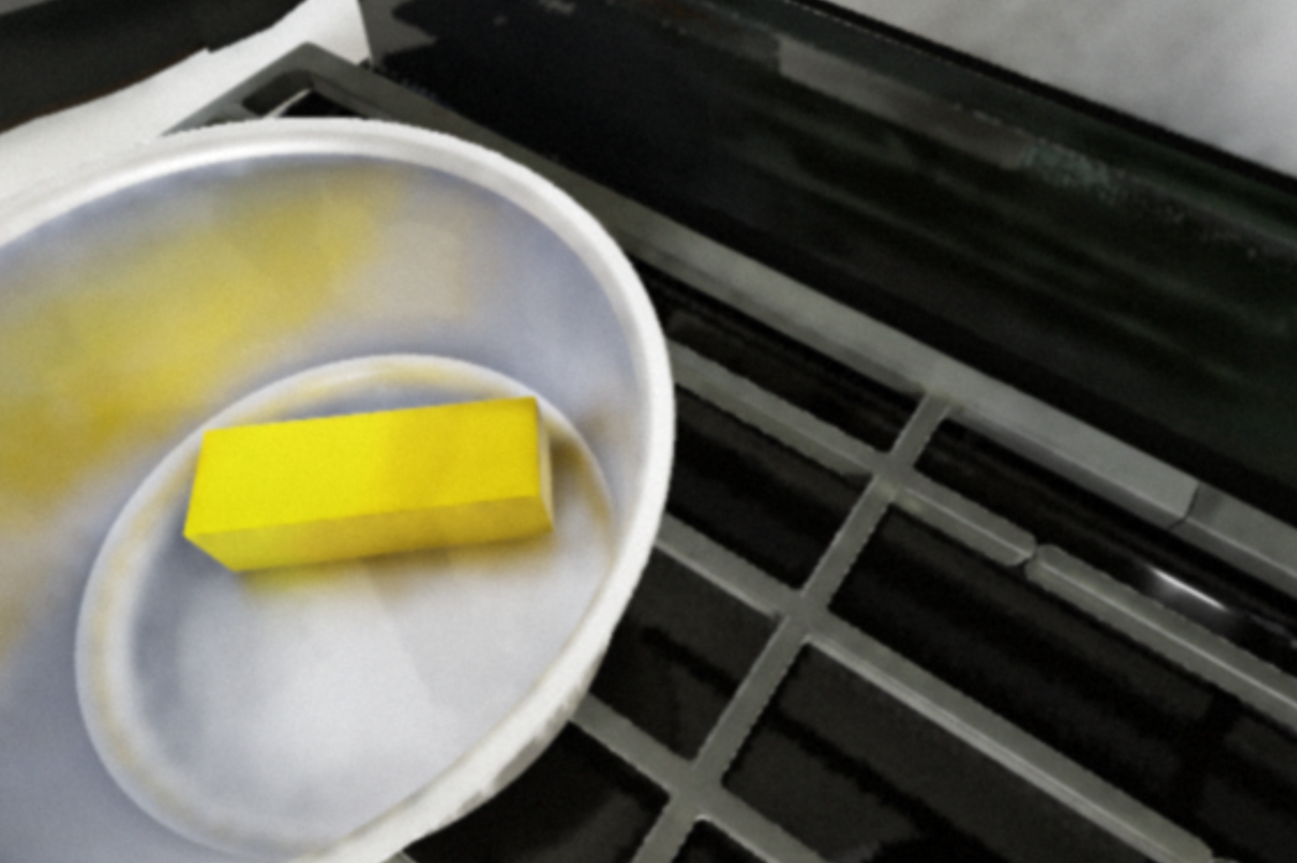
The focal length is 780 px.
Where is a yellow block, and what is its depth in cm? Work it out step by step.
Position in the image: (351, 497)
Opposite edges: (189, 503), (549, 466)
Size in the image = √((549 - 189)² + (503 - 466)²) = 362 px
Physical size ≈ 8.4 cm
Depth = focal length × physical size / size in the image = 780 × 8.4 / 362 = 18.1 cm
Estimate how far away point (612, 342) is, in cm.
15.9
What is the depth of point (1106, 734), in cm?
24.9
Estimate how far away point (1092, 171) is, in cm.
21.2
